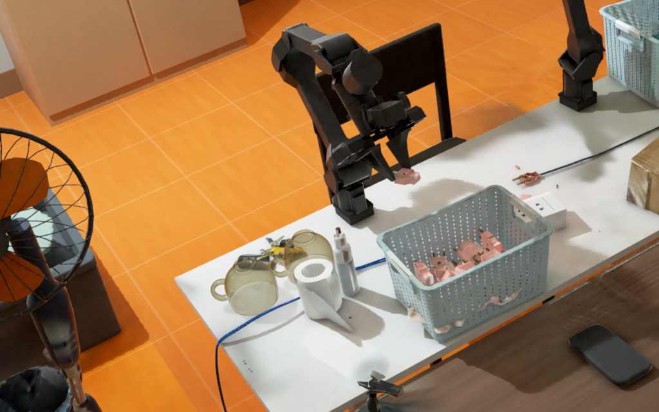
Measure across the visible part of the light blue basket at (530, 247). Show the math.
Actual span ≈ 30.5 cm
Edges: (395, 294), (553, 225)
Span in the image = √((553 - 395)² + (294 - 225)²) = 172 px
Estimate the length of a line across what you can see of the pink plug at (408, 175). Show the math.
Actual span ≈ 4.5 cm
Edges: (395, 177), (420, 175)
Span in the image = √((420 - 395)² + (177 - 175)²) = 25 px
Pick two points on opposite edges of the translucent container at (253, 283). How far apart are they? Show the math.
Actual span ≈ 10.5 cm
Edges: (230, 306), (270, 268)
Span in the image = √((270 - 230)² + (306 - 268)²) = 55 px
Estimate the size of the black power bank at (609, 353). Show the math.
Actual span ≈ 12.8 cm
Edges: (582, 330), (638, 378)
Span in the image = √((638 - 582)² + (378 - 330)²) = 74 px
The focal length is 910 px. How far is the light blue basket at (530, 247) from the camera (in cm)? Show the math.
Distance from the camera = focal length × actual span / span in the image = 910 × 30.5 / 172 = 161.4 cm
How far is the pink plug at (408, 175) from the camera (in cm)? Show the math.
Distance from the camera = focal length × actual span / span in the image = 910 × 4.5 / 25 = 163.8 cm
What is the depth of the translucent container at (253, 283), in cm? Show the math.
Distance from the camera = focal length × actual span / span in the image = 910 × 10.5 / 55 = 173.7 cm
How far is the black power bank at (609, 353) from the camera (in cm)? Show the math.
Distance from the camera = focal length × actual span / span in the image = 910 × 12.8 / 74 = 157.4 cm
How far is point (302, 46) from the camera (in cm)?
174.0
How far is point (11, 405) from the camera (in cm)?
238.2
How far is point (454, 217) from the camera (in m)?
1.670
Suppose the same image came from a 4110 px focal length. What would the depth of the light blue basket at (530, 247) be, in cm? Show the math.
Distance from the camera = focal length × actual span / span in the image = 4110 × 30.5 / 172 = 728.8 cm
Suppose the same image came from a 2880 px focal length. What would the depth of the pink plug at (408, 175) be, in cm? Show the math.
Distance from the camera = focal length × actual span / span in the image = 2880 × 4.5 / 25 = 518.4 cm
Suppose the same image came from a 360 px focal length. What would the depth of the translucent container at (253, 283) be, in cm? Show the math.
Distance from the camera = focal length × actual span / span in the image = 360 × 10.5 / 55 = 68.7 cm
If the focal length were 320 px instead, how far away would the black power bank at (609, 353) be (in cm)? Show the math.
Distance from the camera = focal length × actual span / span in the image = 320 × 12.8 / 74 = 55.4 cm
